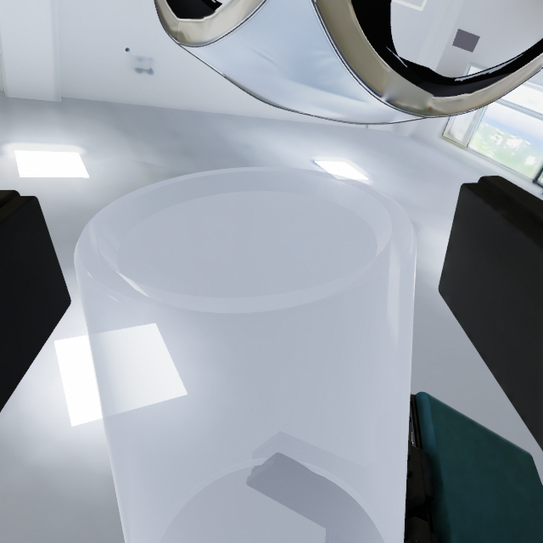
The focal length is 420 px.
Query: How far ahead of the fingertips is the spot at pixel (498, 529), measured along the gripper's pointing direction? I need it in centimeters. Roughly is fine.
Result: Approx. 4cm.
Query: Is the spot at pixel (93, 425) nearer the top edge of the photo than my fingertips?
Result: No.
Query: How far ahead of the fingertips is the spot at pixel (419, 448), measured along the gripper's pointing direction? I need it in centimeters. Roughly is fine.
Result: Approx. 6cm.
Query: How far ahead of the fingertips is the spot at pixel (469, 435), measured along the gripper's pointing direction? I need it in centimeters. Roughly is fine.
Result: Approx. 8cm.
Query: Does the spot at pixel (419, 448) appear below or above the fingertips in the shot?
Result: The spot at pixel (419, 448) appears below the fingertips in the shot.
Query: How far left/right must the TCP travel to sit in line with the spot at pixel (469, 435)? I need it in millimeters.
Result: 116mm right or so.
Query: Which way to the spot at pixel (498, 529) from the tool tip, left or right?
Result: Right, no doubt.
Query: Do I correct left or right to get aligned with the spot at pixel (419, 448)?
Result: Easy: right.
